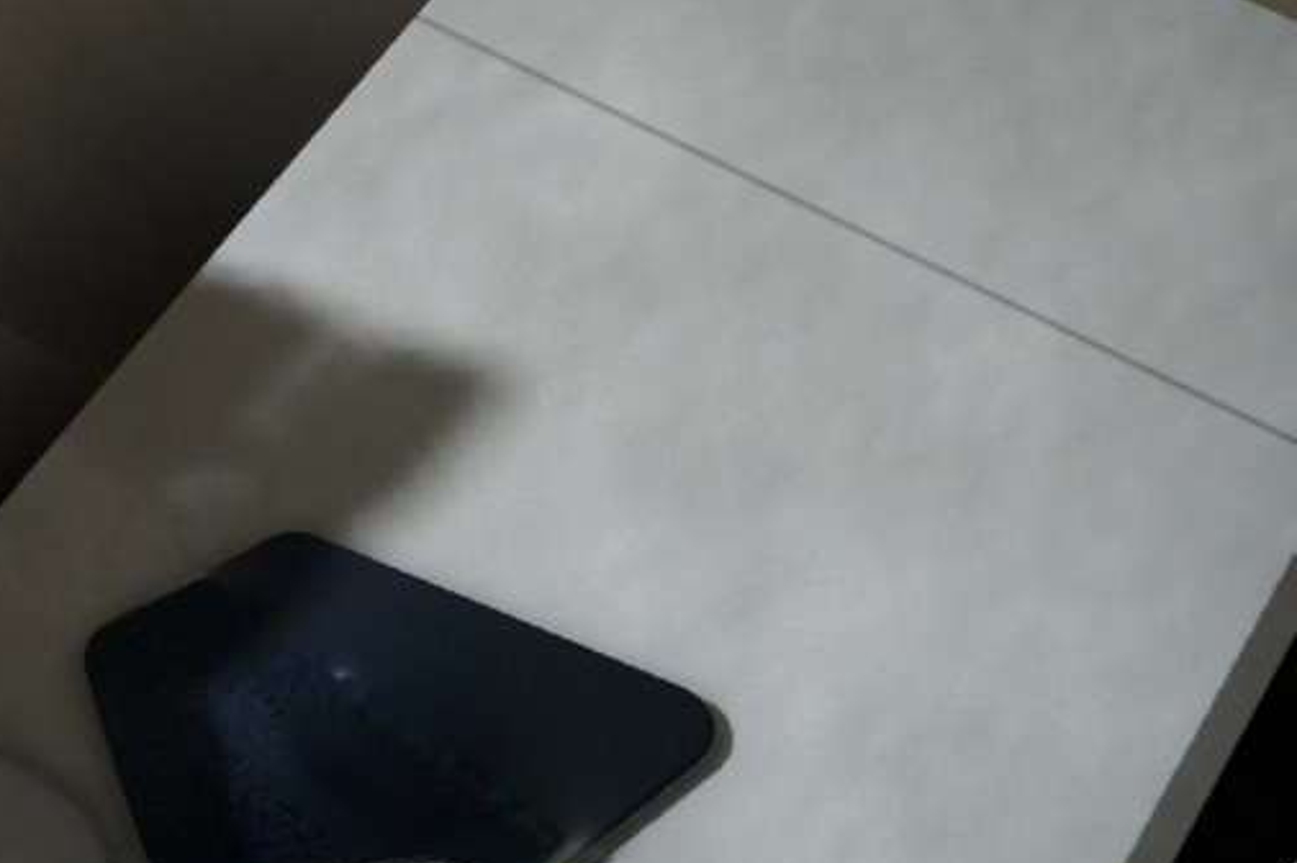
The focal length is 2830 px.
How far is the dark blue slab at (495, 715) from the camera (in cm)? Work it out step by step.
Actual span ~ 28.2 cm
Edges: (97, 709), (713, 719)
Span in pixels = sqrt((713 - 97)**2 + (719 - 709)**2) = 616 px
Depth = focal length * actual span / span in pixels = 2830 * 28.2 / 616 = 129.6 cm
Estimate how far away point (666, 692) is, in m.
1.304
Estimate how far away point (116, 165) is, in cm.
235.3
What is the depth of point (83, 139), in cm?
235.2
